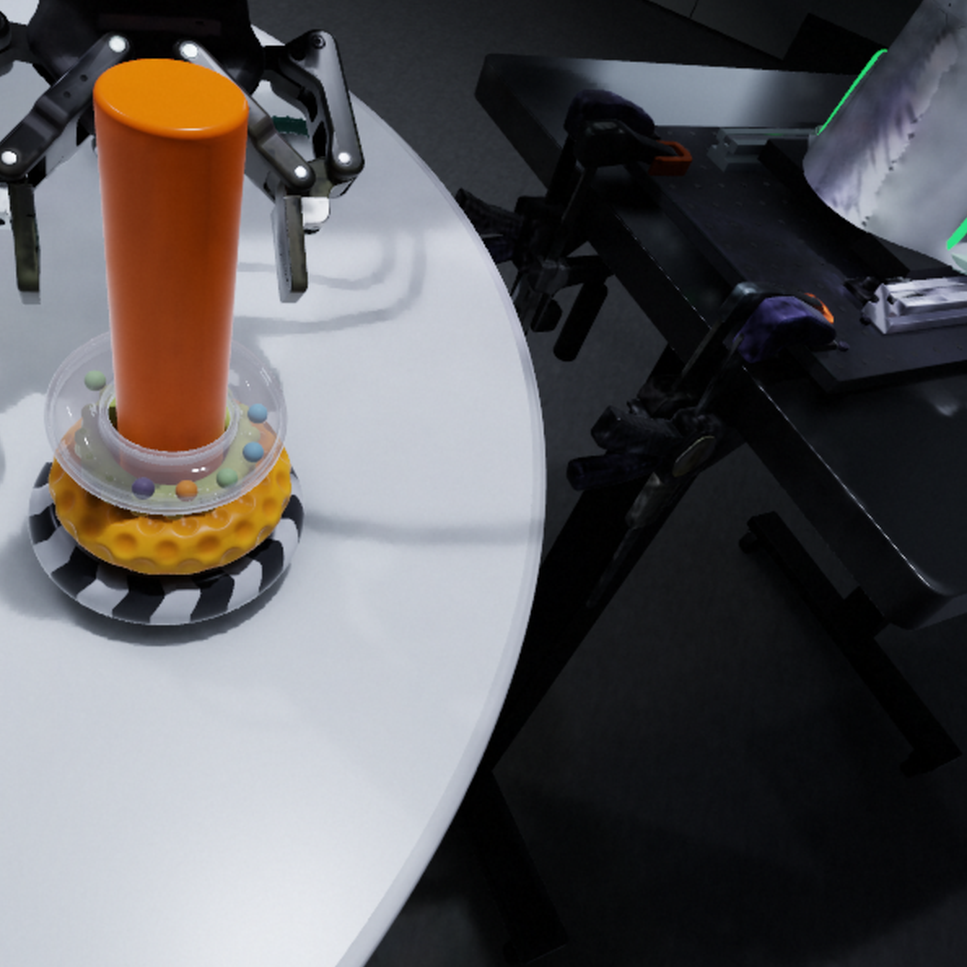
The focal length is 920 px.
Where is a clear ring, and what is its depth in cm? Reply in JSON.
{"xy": [80, 422], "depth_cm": 30.6}
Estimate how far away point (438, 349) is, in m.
0.504
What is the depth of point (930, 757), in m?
1.633
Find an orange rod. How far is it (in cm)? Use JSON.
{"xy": [152, 228], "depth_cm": 25.4}
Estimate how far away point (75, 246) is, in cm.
48.4
